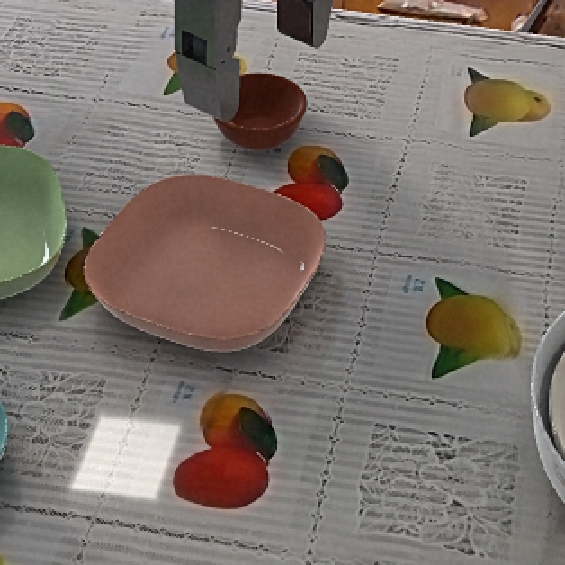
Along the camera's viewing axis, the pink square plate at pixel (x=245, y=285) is 811mm out.
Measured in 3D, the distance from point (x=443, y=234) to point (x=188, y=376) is 220mm.
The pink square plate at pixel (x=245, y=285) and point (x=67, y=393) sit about 142mm from each other.
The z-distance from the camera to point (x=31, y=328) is 789mm.
